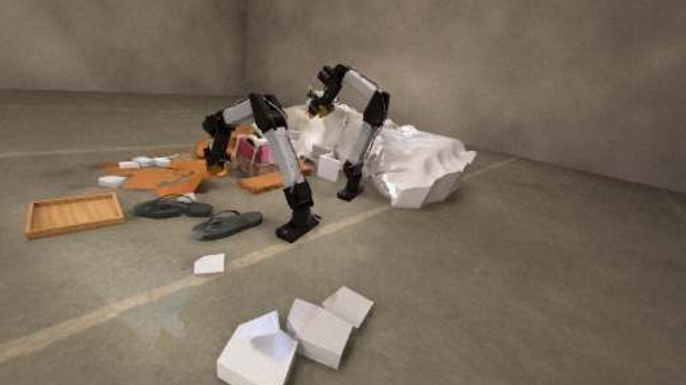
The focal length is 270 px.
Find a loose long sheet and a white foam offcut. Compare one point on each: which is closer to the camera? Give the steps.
Loose long sheet: at (142, 181), depth ~ 113.7 cm
White foam offcut: at (251, 346), depth ~ 49.7 cm
Depths: 49.7 < 113.7
Closer to the camera: white foam offcut
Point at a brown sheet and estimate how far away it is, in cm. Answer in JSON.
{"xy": [195, 181], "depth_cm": 112.2}
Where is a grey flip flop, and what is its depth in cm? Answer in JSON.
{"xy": [156, 206], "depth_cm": 93.0}
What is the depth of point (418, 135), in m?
1.654
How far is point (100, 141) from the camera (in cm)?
153.2
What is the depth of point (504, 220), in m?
1.347
